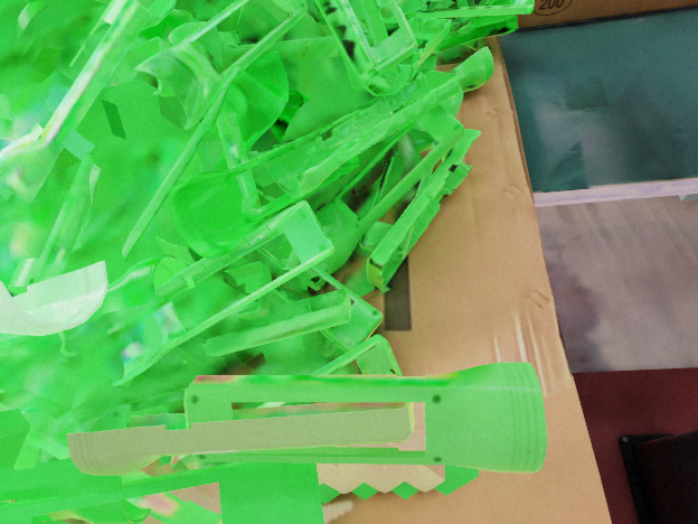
1. Is the camera closer to pixel (370, 121) than to pixel (327, 436)?
(A) No (B) Yes
A
2. Looking at this photo, what's the depth of pixel (539, 452)?
(A) 342 mm (B) 566 mm (C) 206 mm
C
3. Would you say the green housing at pixel (377, 269) sits under 570 mm away from the camera?
(A) Yes (B) No
A
4. Depth to pixel (415, 329), please.
(A) 393 mm (B) 695 mm
A
5. Let me know the depth of pixel (603, 140).
(A) 1138 mm (B) 249 mm (C) 533 mm
C
6. Find the depth of pixel (530, 413).
(A) 206 mm (B) 316 mm (C) 485 mm
A
7. What's the length of the vector from pixel (415, 329) to pixel (603, 140)?
(A) 329 mm (B) 1589 mm (C) 723 mm
A
